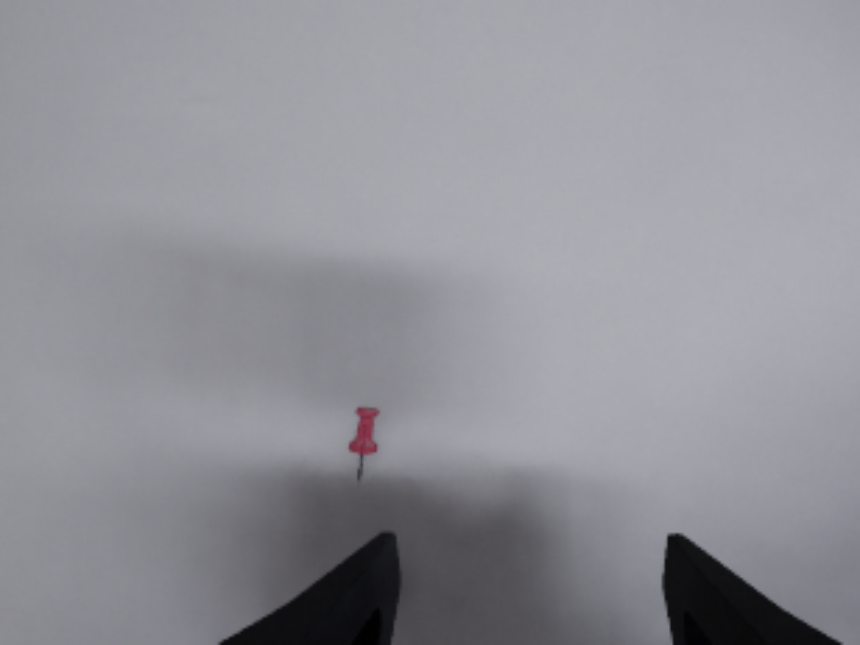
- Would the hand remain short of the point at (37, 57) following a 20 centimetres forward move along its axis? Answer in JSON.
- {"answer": false}
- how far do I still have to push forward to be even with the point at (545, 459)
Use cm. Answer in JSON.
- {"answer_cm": 5.7}
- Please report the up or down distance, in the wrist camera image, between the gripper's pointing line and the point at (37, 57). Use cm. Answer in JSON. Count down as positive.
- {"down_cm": -10.5}
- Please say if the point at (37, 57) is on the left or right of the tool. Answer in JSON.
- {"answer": "left"}
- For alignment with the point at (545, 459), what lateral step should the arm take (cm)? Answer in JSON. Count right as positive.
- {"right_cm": 0.5}
